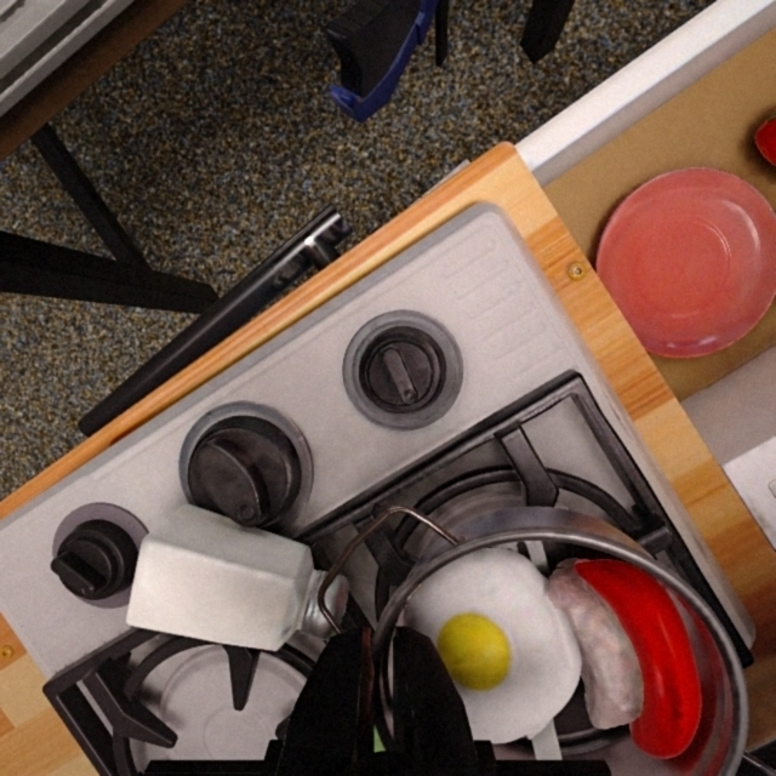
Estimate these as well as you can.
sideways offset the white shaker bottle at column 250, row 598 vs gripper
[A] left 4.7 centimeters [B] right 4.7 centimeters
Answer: [A] left 4.7 centimeters
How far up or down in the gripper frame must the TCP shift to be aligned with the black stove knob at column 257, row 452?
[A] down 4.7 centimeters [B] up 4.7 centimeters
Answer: [B] up 4.7 centimeters
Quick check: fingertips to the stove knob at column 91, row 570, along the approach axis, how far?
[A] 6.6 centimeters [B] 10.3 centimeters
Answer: [A] 6.6 centimeters
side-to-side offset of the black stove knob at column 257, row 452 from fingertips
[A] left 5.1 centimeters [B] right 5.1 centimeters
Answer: [A] left 5.1 centimeters
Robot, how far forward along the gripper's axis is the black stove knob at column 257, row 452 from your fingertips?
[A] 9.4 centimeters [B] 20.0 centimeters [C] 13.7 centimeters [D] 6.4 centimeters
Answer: [D] 6.4 centimeters
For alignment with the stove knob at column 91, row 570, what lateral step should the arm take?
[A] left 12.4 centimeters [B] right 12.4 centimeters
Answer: [A] left 12.4 centimeters
